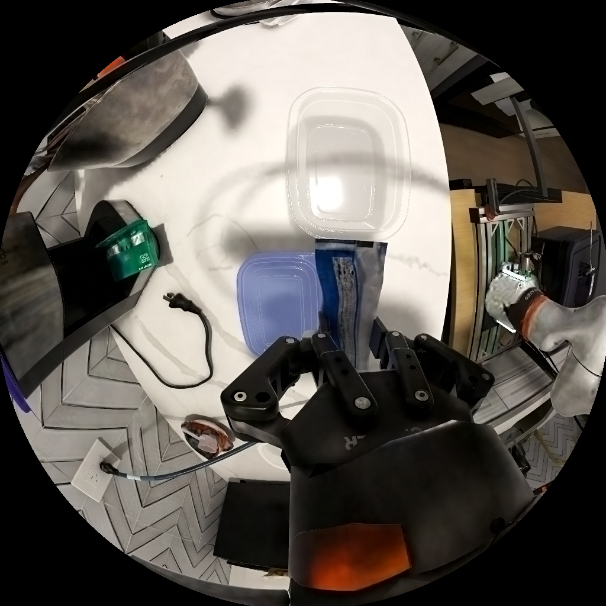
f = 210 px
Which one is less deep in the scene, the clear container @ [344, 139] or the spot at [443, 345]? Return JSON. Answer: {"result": "spot at [443, 345]"}
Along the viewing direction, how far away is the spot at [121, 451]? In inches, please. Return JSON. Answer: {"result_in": 9.7}
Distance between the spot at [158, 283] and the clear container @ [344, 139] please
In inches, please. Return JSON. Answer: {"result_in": 12.9}
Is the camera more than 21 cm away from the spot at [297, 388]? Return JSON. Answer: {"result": true}
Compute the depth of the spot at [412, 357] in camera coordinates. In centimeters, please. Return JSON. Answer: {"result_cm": 9.2}
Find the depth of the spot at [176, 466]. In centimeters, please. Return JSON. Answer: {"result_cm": 39.4}
